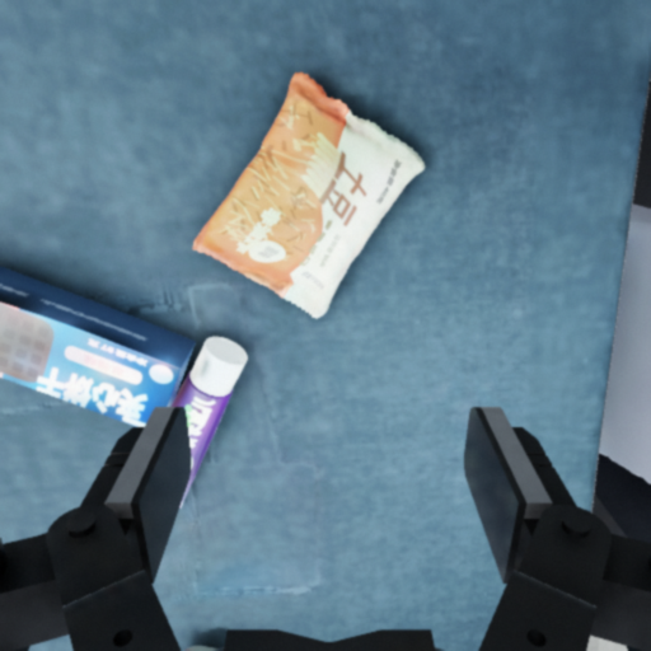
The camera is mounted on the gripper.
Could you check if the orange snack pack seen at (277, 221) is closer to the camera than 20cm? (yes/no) no
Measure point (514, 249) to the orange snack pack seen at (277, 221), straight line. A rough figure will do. 17cm
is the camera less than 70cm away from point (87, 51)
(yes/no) yes
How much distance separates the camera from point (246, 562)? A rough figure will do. 49cm
